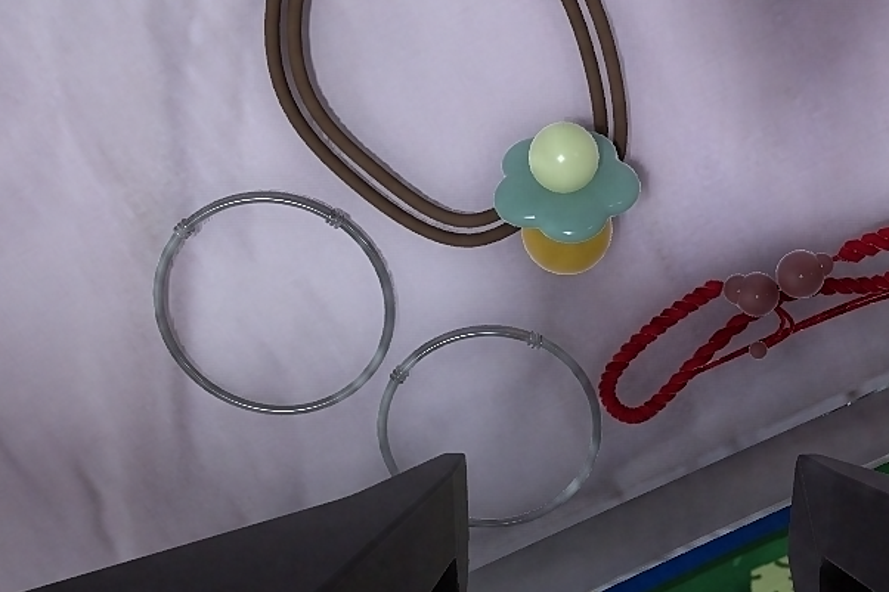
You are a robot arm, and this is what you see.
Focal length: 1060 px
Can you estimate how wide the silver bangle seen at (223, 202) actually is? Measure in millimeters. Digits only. 46
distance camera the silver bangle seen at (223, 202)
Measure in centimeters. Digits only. 19.5
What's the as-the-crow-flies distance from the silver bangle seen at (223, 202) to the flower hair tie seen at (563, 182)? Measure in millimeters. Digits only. 65
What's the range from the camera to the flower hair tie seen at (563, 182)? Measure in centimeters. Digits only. 17.5
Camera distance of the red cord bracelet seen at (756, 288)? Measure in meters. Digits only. 0.200
